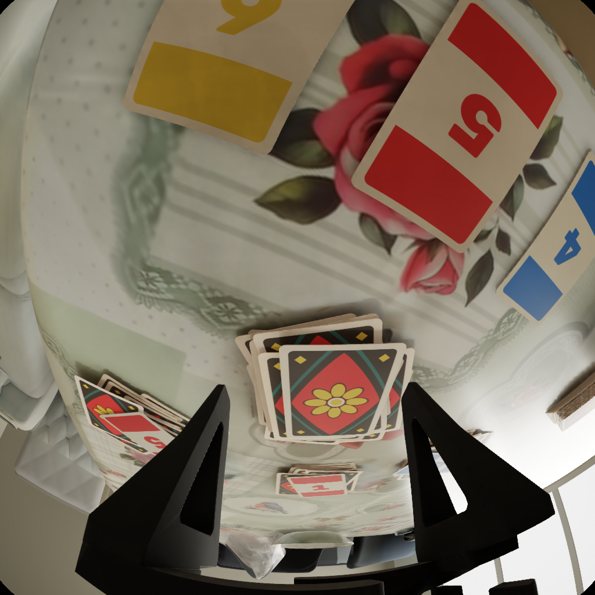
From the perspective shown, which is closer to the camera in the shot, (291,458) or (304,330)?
(304,330)

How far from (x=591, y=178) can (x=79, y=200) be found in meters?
0.22

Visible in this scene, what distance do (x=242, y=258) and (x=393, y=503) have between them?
0.45 meters

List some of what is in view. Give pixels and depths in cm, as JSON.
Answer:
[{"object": "scalloped bowl", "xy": [323, 541], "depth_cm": 47.5}, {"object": "plastic bag", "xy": [247, 538], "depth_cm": 53.5}, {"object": "card", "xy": [495, 110], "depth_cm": 6.3}]

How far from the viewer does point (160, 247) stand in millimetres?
98

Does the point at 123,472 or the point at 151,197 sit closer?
the point at 151,197

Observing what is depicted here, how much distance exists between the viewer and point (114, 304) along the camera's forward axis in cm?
11.5

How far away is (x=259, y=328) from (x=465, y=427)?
19.3 centimetres

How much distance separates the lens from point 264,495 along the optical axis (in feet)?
0.97

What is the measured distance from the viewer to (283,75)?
64 millimetres

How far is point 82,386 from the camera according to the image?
0.15 metres

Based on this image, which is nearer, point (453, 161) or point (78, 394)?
point (453, 161)

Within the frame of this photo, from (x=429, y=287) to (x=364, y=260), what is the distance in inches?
1.27

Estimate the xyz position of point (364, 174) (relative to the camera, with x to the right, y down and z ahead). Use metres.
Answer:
(0.021, -0.039, 0.081)

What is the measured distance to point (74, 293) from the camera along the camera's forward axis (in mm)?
112

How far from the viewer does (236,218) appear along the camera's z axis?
0.09 metres

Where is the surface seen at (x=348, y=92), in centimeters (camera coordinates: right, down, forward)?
(1.5, -6.1, 6.7)

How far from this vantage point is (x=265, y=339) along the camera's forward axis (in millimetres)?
117
